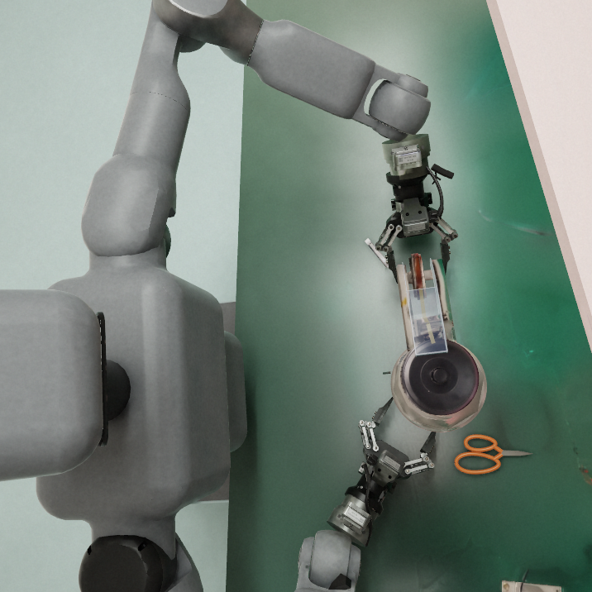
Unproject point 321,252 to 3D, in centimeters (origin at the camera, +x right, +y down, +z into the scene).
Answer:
(5.1, -8.8, 118.2)

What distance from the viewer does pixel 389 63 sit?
1221 mm

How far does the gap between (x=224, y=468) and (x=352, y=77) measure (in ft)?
1.973

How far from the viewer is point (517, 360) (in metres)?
1.074

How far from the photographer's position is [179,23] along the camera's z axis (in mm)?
816

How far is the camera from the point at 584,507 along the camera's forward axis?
1.013 m

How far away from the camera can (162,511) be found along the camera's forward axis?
669mm

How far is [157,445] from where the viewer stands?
0.665m

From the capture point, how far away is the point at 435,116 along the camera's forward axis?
3.877ft

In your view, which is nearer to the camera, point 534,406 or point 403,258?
point 534,406

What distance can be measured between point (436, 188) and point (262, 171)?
0.363 m

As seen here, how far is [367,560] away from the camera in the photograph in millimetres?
1068

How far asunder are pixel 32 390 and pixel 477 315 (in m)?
0.862

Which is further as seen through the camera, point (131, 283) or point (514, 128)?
point (514, 128)

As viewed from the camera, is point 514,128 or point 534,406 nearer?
point 534,406

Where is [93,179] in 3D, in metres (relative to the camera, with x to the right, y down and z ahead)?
(-0.262, -0.151, 0.752)

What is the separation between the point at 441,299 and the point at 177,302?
18.96 inches
